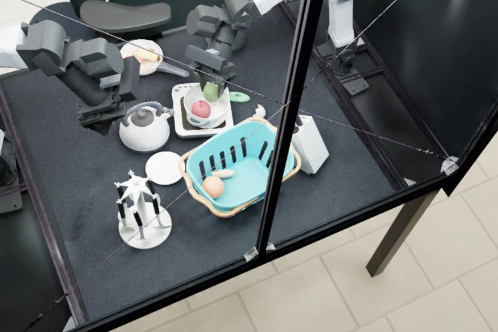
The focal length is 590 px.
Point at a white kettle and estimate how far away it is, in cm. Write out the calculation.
Location: (157, 130)
Endpoints: (121, 121), (169, 132)
Apparent size = sqrt((169 - 121)^2 + (132 - 121)^2) = 49 px
Actual size: about 13.0 cm
Distance = focal length * actual size / apparent size = 590 * 13.0 / 49 = 156.5 cm
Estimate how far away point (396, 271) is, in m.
2.299
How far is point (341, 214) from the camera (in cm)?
152.3
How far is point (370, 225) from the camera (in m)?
2.384
